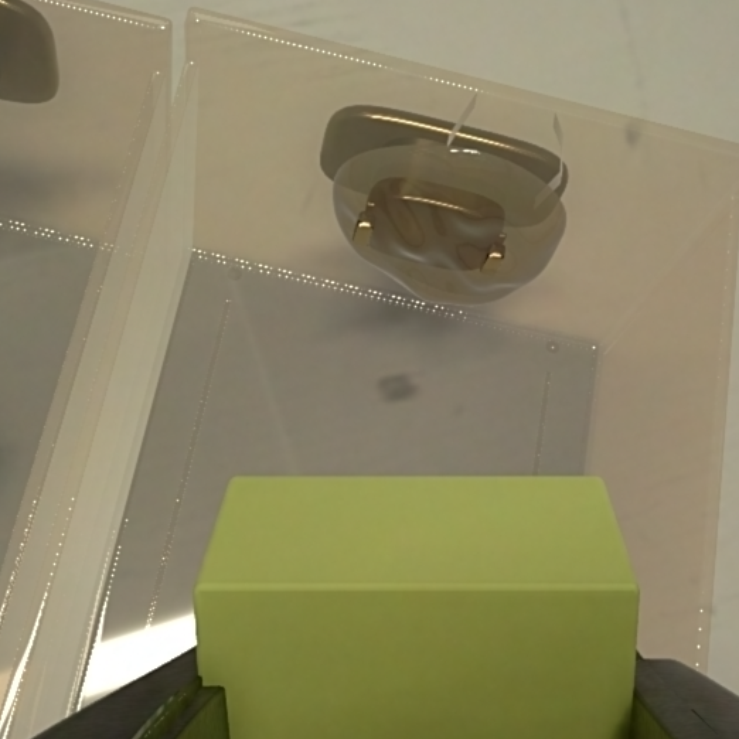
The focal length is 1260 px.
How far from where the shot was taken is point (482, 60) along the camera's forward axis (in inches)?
9.99

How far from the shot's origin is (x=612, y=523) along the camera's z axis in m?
0.098

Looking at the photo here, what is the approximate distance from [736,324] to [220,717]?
6.84 inches

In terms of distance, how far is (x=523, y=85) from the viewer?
25.3cm

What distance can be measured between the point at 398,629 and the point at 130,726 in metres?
0.021

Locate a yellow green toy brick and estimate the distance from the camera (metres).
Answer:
[455,674], 0.092 metres

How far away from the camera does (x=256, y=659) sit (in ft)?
0.302

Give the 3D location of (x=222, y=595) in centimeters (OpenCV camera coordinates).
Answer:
(-1.0, 1.6, 9.0)

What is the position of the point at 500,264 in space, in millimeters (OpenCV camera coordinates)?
(20, -16, 196)

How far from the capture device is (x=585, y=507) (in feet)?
0.331

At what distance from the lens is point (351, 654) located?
9.2 cm

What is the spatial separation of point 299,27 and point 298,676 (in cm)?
18.2

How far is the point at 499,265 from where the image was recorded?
0.196 metres

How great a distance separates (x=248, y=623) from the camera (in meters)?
0.091
